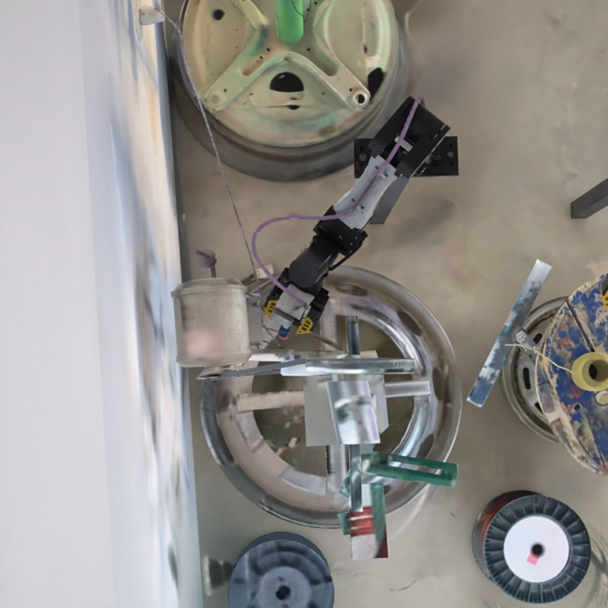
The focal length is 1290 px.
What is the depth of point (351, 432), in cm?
226.3
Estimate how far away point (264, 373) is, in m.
2.447
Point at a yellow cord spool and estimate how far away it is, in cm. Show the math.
Pixel: (599, 383)
Opposite edges: (589, 353), (589, 390)
Size in the image = 390 − 353 = 37 px
True size ≈ 7.5 cm
Distance from the camera = focal length × true size ÷ size in the image = 1290 × 7.5 ÷ 37 = 261.5 cm
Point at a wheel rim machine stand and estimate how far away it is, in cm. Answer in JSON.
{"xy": [214, 318], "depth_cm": 237.6}
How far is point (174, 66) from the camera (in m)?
3.453
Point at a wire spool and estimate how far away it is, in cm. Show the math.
Pixel: (541, 558)
Opposite edges: (498, 587), (565, 503)
Size in the image = √((565 − 498)² + (587 − 503)²) = 107 px
True size ≈ 26.4 cm
Distance from the camera = focal length × true size ÷ size in the image = 1290 × 26.4 ÷ 107 = 318.3 cm
